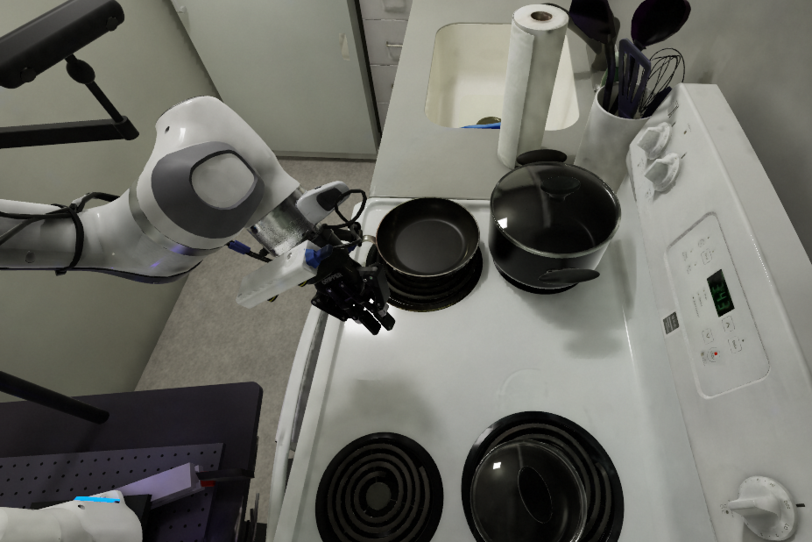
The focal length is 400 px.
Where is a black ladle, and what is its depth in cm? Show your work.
Pixel: (653, 11)
Edges: (645, 0), (670, 36)
Apparent span = sqrt((670 - 645)^2 + (36 - 0)^2) = 44 px
True span: about 7.4 cm
Depth = focal length * true span / apparent span = 400 * 7.4 / 44 = 67.3 cm
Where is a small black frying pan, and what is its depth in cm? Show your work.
Pixel: (416, 251)
Edges: (388, 263), (468, 210)
Apparent span = sqrt((468 - 388)^2 + (263 - 210)^2) = 96 px
True span: about 19.9 cm
Depth = focal length * true span / apparent span = 400 * 19.9 / 96 = 82.9 cm
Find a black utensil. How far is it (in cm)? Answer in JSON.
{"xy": [581, 12], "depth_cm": 70.5}
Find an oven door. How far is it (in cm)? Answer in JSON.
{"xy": [281, 474], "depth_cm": 67.1}
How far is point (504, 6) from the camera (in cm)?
131.2
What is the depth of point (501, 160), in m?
0.932
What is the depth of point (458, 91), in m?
1.399
